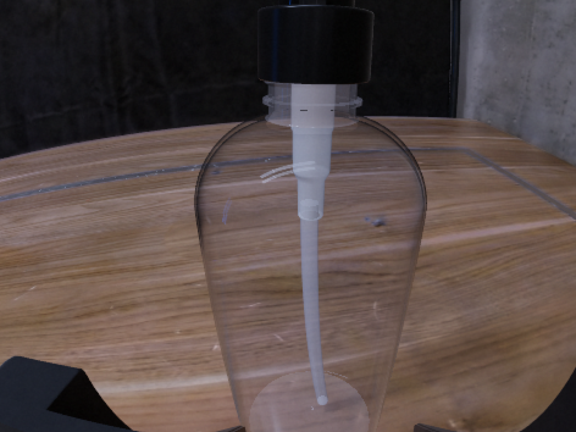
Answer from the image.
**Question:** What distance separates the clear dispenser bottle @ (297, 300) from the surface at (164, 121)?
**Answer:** 724 millimetres

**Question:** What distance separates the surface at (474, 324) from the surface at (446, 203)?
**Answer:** 199 millimetres

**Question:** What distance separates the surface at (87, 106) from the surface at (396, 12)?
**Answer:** 701 millimetres

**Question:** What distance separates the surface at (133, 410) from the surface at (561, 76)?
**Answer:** 828 millimetres

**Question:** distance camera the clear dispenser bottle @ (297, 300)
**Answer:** 87 millimetres

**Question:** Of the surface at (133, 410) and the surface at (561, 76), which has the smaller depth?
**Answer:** The surface at (133, 410)

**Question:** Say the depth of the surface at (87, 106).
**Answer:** 660 millimetres

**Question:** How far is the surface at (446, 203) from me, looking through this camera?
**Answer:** 393 millimetres

